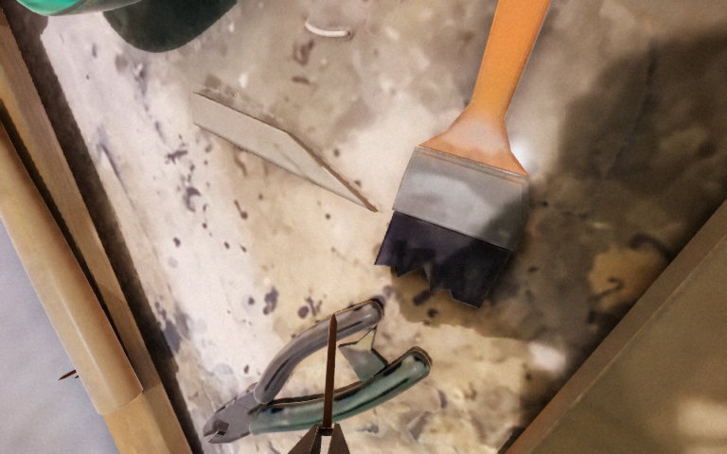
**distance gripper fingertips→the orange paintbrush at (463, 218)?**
The orange paintbrush at (463, 218) is 99 mm away.

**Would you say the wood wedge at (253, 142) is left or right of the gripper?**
Should be left.

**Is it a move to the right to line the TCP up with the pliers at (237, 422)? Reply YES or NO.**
NO

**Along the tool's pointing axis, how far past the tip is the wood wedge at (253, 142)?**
I'd say 104 mm.

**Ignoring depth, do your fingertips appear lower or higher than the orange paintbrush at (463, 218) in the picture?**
In the picture, the fingertips appear lower than the orange paintbrush at (463, 218).

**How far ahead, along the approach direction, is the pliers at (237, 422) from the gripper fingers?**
That'd be 143 mm.

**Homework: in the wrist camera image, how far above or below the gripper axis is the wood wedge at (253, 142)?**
Approximately 110 mm up.

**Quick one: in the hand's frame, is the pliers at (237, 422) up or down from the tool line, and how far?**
Move 81 mm down.

